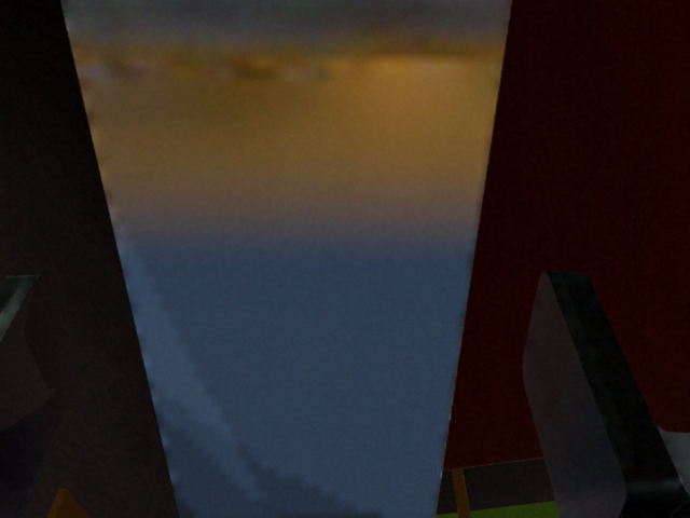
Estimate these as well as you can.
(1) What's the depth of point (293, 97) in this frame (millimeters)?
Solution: I'd estimate 75 millimeters.
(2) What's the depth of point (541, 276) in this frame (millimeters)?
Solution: I'd estimate 97 millimeters.
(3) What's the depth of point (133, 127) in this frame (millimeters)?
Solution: I'd estimate 77 millimeters.
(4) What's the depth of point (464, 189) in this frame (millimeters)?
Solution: I'd estimate 81 millimeters.
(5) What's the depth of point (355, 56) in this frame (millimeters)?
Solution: I'd estimate 72 millimeters.
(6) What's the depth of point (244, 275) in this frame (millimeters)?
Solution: I'd estimate 89 millimeters.
